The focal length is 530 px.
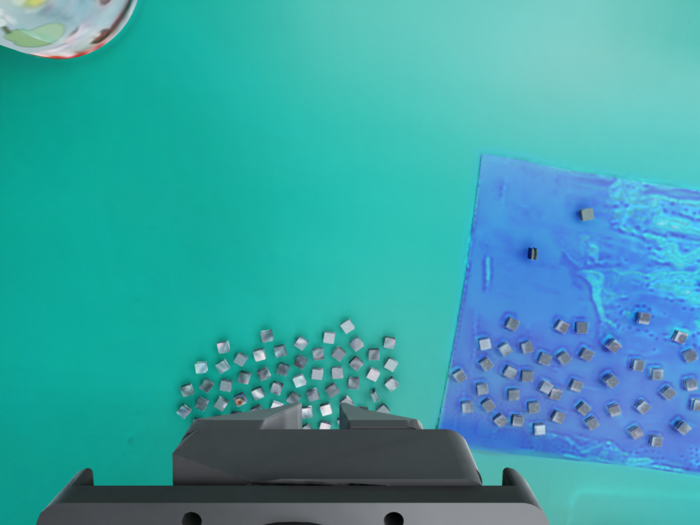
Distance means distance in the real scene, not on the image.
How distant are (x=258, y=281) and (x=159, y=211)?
61 mm

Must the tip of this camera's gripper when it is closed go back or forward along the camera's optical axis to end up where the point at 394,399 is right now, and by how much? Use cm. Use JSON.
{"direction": "forward", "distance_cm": 7.8}

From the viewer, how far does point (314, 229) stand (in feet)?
0.897

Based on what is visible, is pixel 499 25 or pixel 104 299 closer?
pixel 499 25

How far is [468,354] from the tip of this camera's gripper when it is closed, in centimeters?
10.5

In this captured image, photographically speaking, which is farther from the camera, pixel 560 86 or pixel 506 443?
pixel 506 443

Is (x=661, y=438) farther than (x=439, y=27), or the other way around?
(x=661, y=438)

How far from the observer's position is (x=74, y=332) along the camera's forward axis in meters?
0.283

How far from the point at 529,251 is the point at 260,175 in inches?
5.55

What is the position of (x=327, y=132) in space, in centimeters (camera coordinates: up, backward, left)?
(6.5, -26.5, 1.1)

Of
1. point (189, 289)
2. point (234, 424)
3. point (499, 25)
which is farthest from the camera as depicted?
point (189, 289)

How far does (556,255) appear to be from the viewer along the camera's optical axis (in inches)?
10.82

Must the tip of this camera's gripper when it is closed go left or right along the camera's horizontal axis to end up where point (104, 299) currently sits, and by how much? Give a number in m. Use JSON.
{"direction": "left", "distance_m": 0.117}

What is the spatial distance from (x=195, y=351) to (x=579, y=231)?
0.210 meters

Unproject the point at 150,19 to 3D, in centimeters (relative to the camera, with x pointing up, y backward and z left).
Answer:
(11.6, -25.6, 9.6)

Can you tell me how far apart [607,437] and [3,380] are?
329 millimetres

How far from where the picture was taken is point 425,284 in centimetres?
27.8

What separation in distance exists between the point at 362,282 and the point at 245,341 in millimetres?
70

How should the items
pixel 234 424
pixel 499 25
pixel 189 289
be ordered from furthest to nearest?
pixel 189 289
pixel 499 25
pixel 234 424

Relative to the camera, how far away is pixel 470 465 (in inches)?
4.61

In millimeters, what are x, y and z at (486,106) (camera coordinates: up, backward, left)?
(77, -263, -68)

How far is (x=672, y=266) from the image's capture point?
0.276m

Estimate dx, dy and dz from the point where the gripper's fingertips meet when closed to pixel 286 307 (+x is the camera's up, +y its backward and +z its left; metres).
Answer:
(0.038, -0.069, 0.022)

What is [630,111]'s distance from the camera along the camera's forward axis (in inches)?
10.39

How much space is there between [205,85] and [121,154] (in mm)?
55

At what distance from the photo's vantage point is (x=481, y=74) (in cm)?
26.1

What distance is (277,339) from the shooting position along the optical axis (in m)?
0.283
